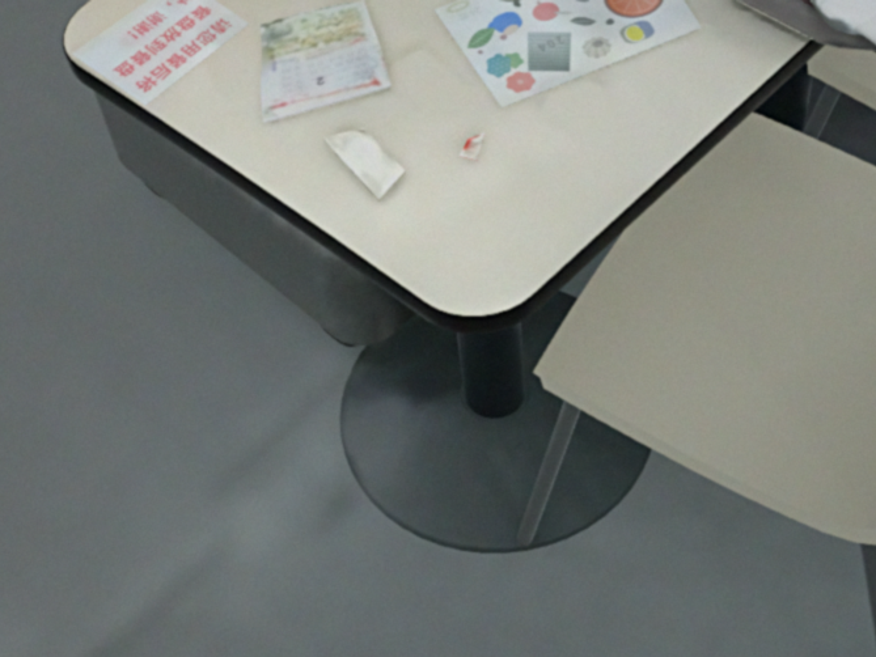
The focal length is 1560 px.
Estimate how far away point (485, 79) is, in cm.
142.5
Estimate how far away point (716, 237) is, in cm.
167.4
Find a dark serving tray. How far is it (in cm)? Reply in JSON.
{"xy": [816, 26], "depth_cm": 138.5}
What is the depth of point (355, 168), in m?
1.379
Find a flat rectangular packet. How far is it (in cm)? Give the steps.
Location: (331, 37)
Edges: (260, 73), (378, 41)
Span in the image = sqrt((378 - 260)^2 + (73 - 41)^2) = 122 px
Real span: about 11.5 cm
Depth = focal length * real span / span in the image = 1560 * 11.5 / 122 = 147.0 cm
